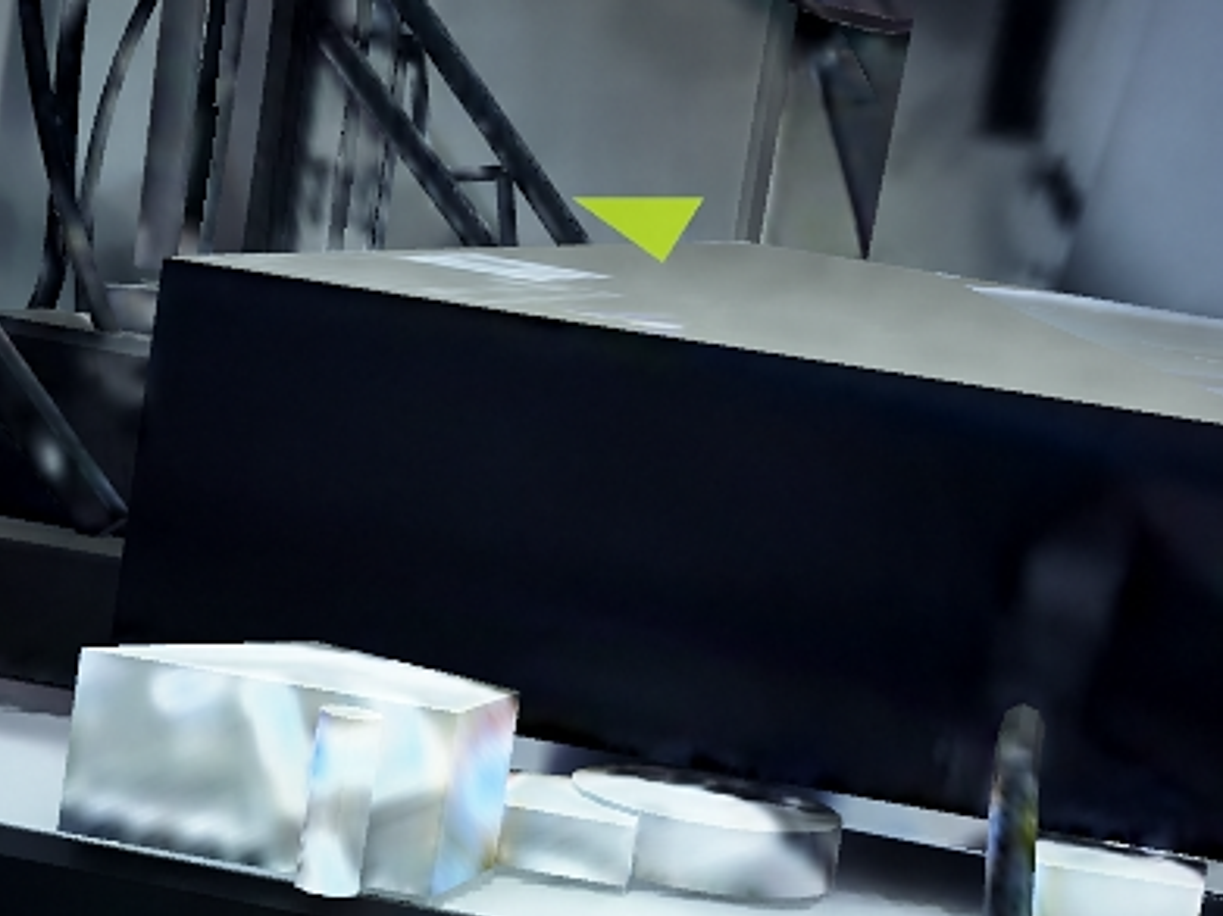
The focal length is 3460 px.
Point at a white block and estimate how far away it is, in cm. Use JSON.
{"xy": [395, 761], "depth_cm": 42.7}
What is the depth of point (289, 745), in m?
0.427
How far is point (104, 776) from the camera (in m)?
0.430
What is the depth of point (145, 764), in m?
0.429
